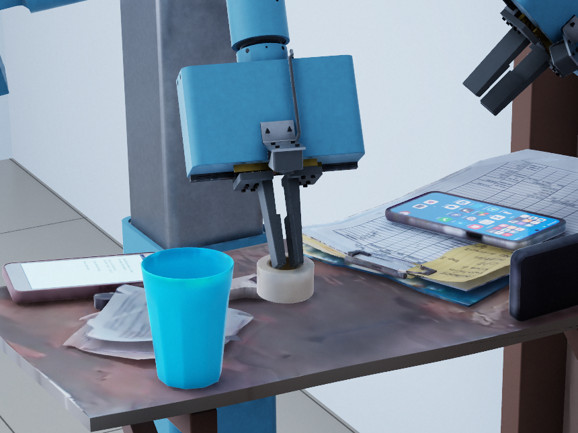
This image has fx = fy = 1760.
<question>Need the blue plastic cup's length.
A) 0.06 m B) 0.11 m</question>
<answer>B)</answer>
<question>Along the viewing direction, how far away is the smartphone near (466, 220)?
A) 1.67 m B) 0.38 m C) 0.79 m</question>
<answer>A)</answer>
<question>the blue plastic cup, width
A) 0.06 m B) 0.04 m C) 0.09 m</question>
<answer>A)</answer>
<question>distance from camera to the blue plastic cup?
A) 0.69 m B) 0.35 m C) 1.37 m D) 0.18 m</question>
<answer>C)</answer>
